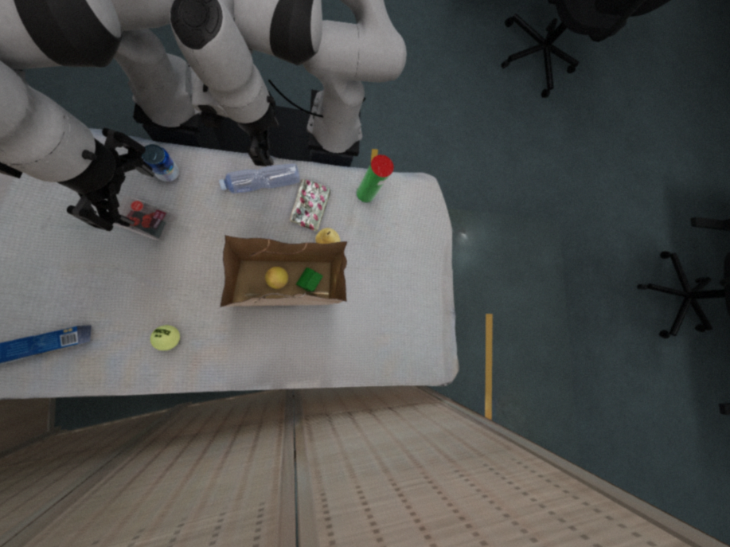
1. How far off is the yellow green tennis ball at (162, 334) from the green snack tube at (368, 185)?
~69.5 centimetres.
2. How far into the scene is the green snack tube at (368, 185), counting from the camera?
~96.0 centimetres.
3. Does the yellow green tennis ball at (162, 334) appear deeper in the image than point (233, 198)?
No.
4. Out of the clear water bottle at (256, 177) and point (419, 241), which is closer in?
The clear water bottle at (256, 177).
